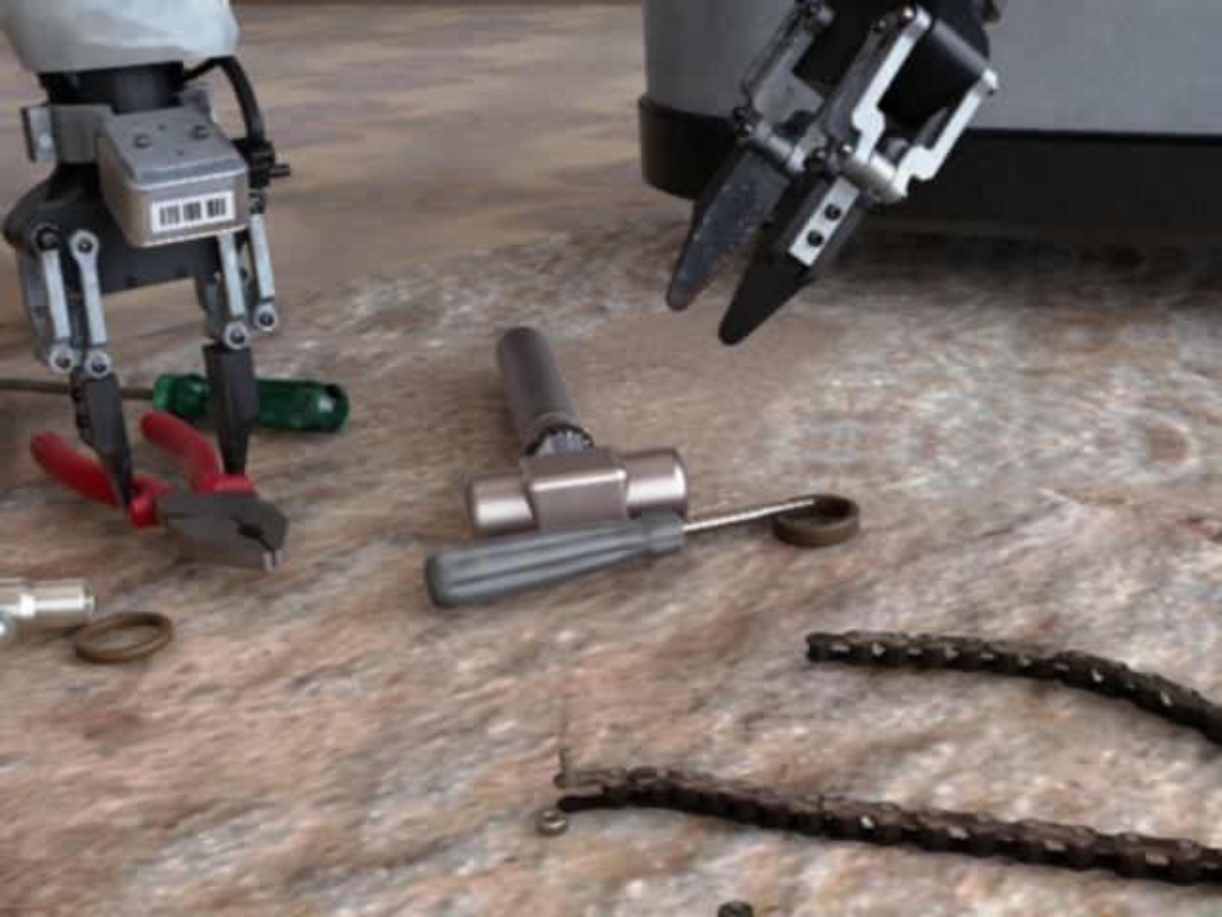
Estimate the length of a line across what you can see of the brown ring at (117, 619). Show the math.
Actual size ~ 3.3 cm
Edges: (72, 646), (173, 629)
Apparent size = sqrt((173 - 72)**2 + (646 - 629)**2) = 102 px
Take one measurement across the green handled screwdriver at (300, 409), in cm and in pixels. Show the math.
Actual size ~ 2.4 cm
Edges: (299, 433), (303, 378)
Apparent size = sqrt((303 - 299)**2 + (433 - 378)**2) = 55 px
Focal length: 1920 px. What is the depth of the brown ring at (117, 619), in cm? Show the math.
Distance = focal length * actual size / apparent size = 1920 * 3.3 / 102 = 62.1 cm
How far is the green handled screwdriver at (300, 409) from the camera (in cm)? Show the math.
Distance = focal length * actual size / apparent size = 1920 * 2.4 / 55 = 83.8 cm
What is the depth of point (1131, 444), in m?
0.764
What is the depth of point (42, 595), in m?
0.658
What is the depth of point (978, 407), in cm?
81.8
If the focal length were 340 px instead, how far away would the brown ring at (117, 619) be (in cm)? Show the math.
Distance = focal length * actual size / apparent size = 340 * 3.3 / 102 = 11.0 cm
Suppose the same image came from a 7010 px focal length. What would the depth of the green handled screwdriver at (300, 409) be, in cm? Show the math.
Distance = focal length * actual size / apparent size = 7010 * 2.4 / 55 = 305.9 cm
